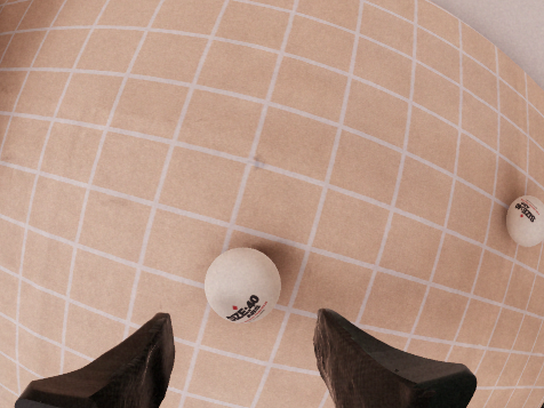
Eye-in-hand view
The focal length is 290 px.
* **tool tip to the white table tennis ball at pixel <248, 289>:** 2.2 cm
* **tool tip to the spot at <521, 184>:** 26.3 cm
